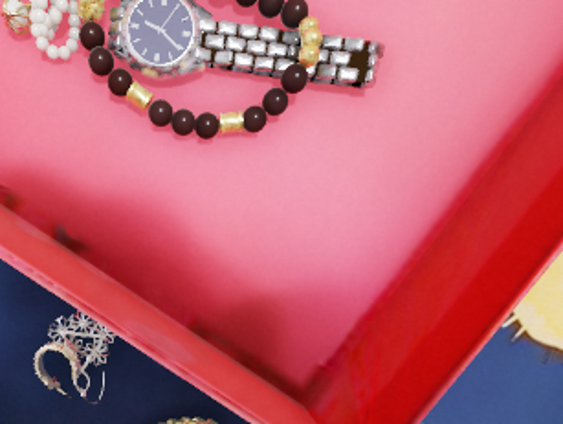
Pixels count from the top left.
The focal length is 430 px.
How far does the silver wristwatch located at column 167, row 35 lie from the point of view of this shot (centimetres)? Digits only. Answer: 13.8
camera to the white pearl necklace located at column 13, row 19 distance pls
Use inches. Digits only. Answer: 5.0
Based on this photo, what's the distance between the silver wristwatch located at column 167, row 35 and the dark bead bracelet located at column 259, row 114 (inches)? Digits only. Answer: 1.4
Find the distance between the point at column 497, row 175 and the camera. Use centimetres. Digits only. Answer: 16.1
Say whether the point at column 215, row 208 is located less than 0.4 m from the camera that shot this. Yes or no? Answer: Yes
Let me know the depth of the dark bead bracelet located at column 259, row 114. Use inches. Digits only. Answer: 5.6
